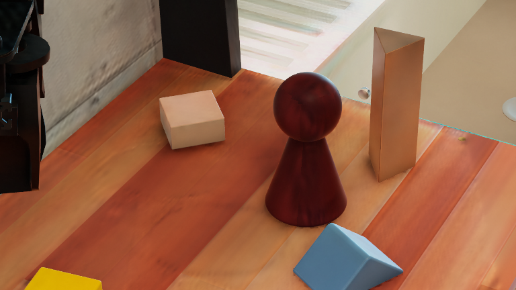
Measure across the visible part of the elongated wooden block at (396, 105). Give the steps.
Actual size ≈ 2.4 cm
Edge pixels: (371, 104), (419, 106)
Size in pixels = √((419 − 371)² + (106 − 104)²) = 48 px
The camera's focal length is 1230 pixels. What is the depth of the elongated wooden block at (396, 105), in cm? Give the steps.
Depth = focal length × actual size / size in pixels = 1230 × 2.4 / 48 = 61.5 cm
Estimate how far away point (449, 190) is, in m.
0.599
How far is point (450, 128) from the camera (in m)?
0.641
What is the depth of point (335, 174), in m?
0.577
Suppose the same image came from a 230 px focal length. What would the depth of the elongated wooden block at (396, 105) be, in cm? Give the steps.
Depth = focal length × actual size / size in pixels = 230 × 2.4 / 48 = 11.5 cm
